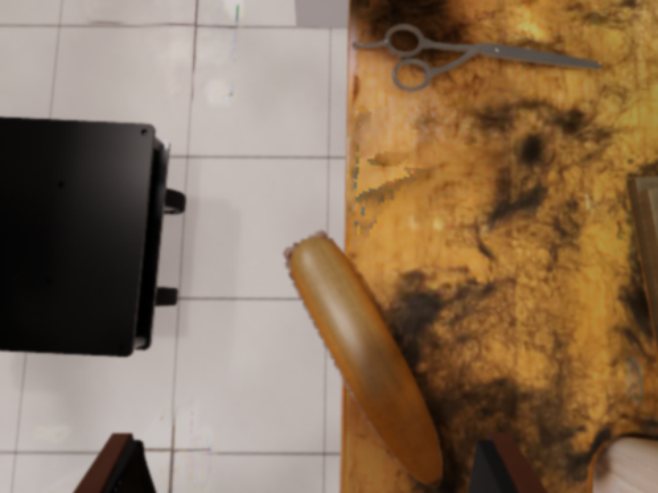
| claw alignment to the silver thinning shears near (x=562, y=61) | 16.4cm to the right, then 9.5cm up |
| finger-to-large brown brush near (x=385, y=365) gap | 12.4cm |
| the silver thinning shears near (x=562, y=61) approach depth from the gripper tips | 23.0cm |
